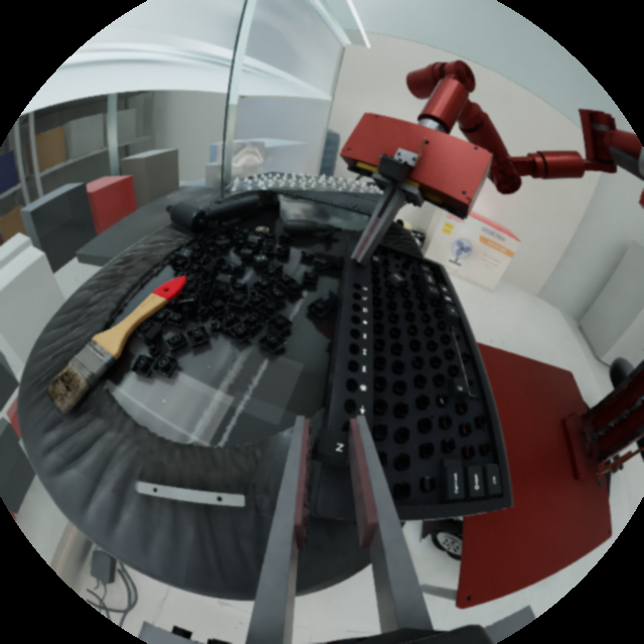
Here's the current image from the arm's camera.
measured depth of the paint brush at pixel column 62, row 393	11.0 centimeters.
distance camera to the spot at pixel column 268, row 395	17.3 centimeters.
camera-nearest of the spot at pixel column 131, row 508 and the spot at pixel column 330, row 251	The spot at pixel column 131, row 508.
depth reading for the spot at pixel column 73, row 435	10.6 centimeters.
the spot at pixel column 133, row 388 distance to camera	15.0 centimeters.
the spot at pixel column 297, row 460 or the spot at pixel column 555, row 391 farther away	The spot at pixel column 555, row 391.
